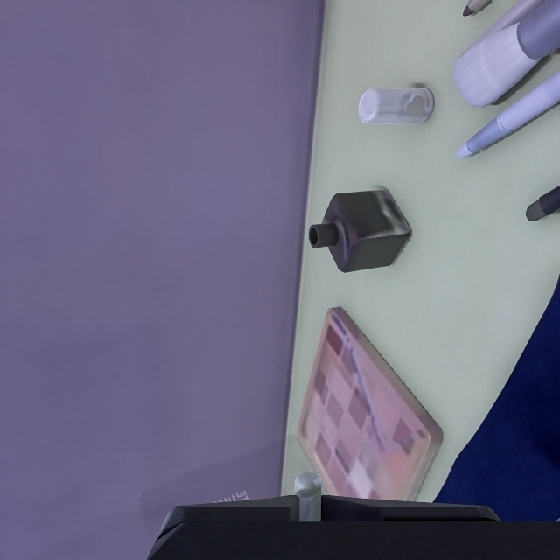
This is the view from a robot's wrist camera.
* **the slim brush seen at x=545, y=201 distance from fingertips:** 5.1 inches.
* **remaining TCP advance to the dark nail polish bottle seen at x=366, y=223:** 4.0 inches.
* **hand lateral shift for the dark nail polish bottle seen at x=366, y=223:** 1.3 inches to the right.
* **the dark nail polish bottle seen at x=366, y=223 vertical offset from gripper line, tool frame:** 3.6 inches up.
